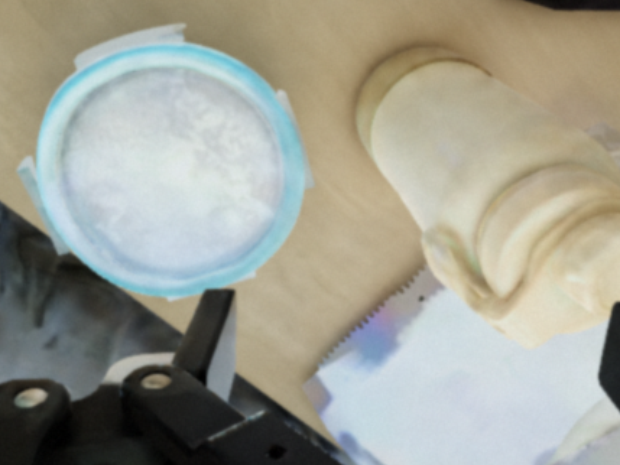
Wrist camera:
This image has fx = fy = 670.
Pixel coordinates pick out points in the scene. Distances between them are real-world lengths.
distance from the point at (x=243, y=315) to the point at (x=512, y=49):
11.3 inches
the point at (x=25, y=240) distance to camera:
20.7 inches
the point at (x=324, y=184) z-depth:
19.8 inches
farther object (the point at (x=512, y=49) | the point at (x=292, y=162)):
the point at (x=512, y=49)
